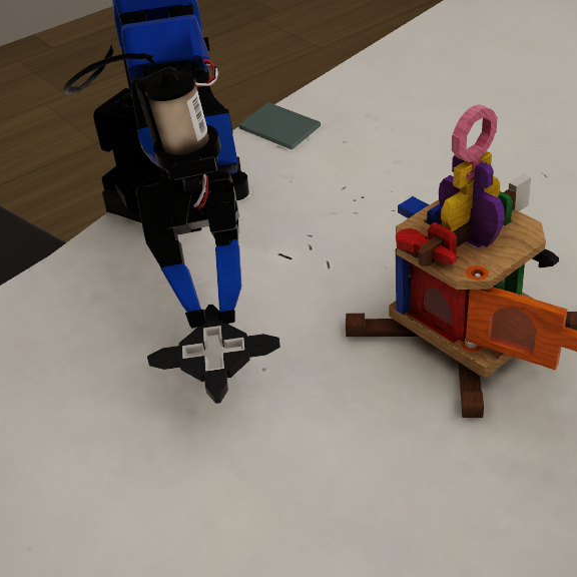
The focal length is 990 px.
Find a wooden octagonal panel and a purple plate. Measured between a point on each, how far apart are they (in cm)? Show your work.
Wooden octagonal panel: at (492, 264), depth ≈ 65.2 cm
Purple plate: at (486, 227), depth ≈ 65.7 cm
Gap in the image plane ≈ 2.5 cm
Depth gap = 65.7 - 65.2 = 0.5 cm
Total distance = √(gap in the image plane² + depth gap²) = √(2.5² + 0.5²) = 2.5 cm
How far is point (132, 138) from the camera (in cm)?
84.8
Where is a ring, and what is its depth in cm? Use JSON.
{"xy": [474, 159], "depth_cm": 63.4}
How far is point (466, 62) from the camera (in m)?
1.06
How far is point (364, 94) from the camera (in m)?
1.02
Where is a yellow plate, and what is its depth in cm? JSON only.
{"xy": [452, 206], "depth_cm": 64.3}
